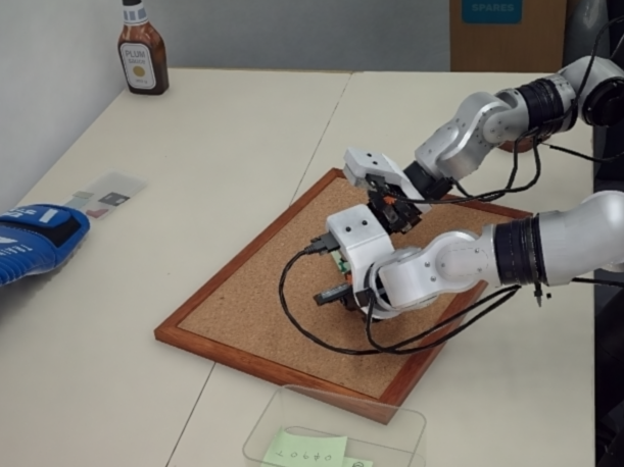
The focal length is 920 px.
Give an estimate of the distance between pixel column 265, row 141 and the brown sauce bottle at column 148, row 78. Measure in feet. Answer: 0.9
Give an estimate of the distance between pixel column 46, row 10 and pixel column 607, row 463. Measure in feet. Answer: 3.4
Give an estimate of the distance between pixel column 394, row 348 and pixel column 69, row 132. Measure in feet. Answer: 2.6
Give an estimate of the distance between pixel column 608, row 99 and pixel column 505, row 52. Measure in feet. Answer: 4.5
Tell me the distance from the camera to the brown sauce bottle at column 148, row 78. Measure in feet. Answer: 5.2
